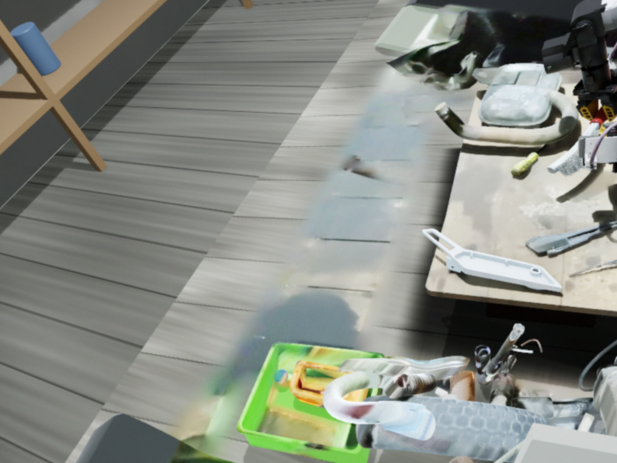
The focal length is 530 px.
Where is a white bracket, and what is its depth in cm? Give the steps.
Pixel: (457, 257)
Opposite edges: (440, 248), (560, 290)
Size in pixels = √((560 - 440)² + (290 - 248)²) = 127 px
Real size ≈ 26.6 cm
Distance from the camera = focal length × real size / size in pixels = 530 × 26.6 / 127 = 111.0 cm
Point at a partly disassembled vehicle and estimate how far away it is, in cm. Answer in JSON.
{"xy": [439, 431], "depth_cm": 90.3}
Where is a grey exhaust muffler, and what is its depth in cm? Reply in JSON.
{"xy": [527, 95], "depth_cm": 142.2}
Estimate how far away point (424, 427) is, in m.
0.70
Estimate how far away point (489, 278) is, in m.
1.16
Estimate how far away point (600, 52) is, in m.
1.16
